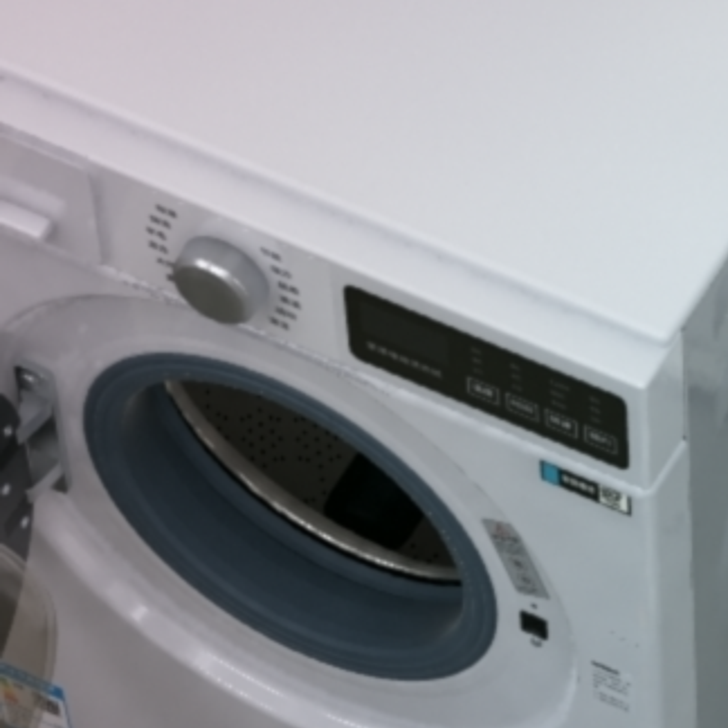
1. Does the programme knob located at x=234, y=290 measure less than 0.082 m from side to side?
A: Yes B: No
A
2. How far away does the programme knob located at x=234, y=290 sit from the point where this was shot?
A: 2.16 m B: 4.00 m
B
